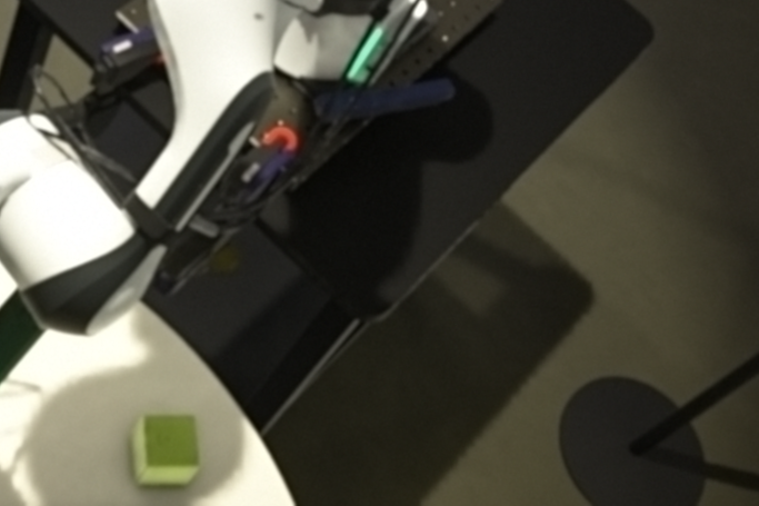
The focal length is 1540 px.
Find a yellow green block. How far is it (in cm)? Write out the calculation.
Position in the image: (177, 462)
Opposite edges: (165, 414), (165, 483)
Apparent size = 483 − 414 = 69 px
True size ≈ 7.0 cm
Distance from the camera = focal length × true size ÷ apparent size = 1540 × 7.0 ÷ 69 = 156.2 cm
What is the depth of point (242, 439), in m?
1.549
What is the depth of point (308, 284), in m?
2.211
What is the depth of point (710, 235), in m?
2.784
